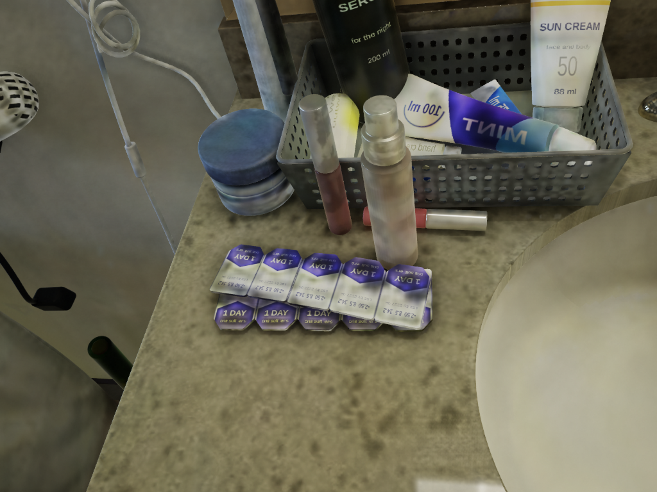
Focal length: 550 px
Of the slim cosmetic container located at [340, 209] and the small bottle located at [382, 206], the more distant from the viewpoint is the slim cosmetic container.
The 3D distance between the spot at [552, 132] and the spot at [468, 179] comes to 0.07 metres.
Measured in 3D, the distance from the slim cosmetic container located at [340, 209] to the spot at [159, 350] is 0.16 metres.
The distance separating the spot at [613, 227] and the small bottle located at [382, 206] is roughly 0.21 metres.
